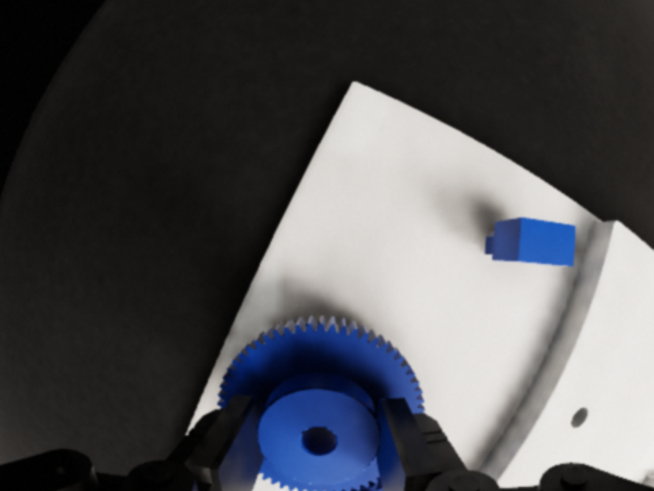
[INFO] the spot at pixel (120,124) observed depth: 11 cm
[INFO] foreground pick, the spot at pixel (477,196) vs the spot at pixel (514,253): the spot at pixel (514,253)
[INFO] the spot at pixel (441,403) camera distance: 10 cm
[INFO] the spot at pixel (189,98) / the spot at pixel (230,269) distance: 7 cm
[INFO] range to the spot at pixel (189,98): 11 cm
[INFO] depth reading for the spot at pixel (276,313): 10 cm
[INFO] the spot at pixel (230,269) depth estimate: 11 cm
